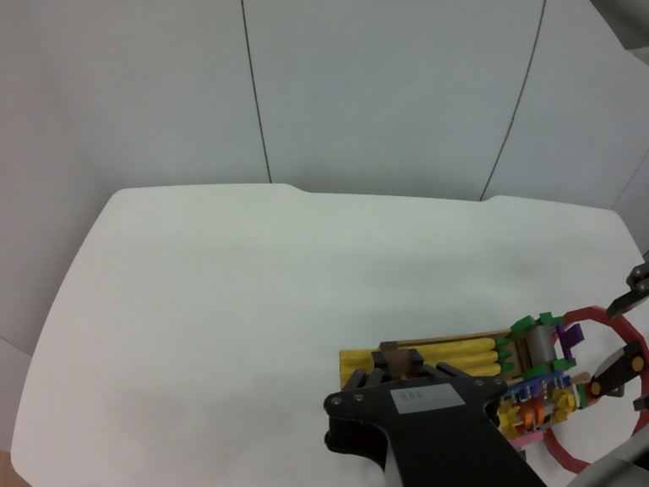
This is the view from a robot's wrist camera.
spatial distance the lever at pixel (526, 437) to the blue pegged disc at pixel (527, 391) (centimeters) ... 3.8
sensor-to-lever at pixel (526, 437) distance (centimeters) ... 15.4
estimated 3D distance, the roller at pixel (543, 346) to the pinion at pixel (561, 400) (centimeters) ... 6.6
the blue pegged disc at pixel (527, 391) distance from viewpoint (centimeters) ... 17.3
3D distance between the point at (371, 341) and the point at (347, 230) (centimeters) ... 17.5
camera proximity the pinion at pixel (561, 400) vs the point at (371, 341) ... pinion at pixel (561, 400)
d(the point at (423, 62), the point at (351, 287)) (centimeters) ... 32.2
